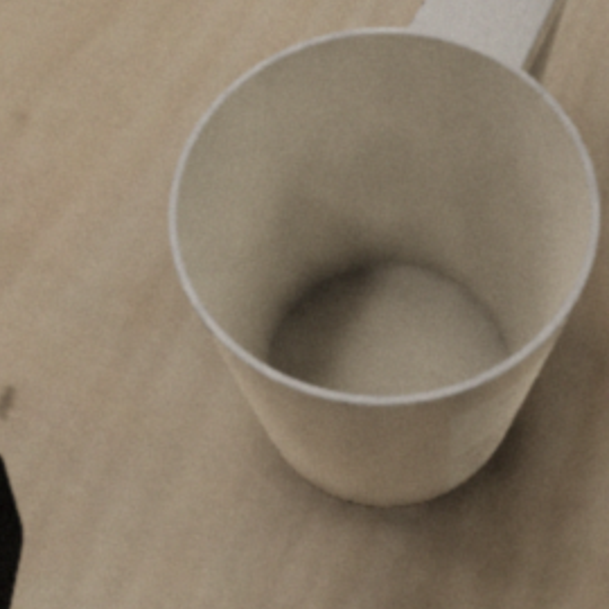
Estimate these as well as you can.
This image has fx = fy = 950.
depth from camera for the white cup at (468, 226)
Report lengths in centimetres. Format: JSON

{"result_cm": 22.8}

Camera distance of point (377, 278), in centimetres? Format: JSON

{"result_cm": 26.2}

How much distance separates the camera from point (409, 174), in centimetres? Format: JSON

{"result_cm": 22.0}

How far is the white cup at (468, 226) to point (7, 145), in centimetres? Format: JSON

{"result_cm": 14.9}

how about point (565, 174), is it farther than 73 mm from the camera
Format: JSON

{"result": true}

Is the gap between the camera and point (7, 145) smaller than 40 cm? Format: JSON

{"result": true}

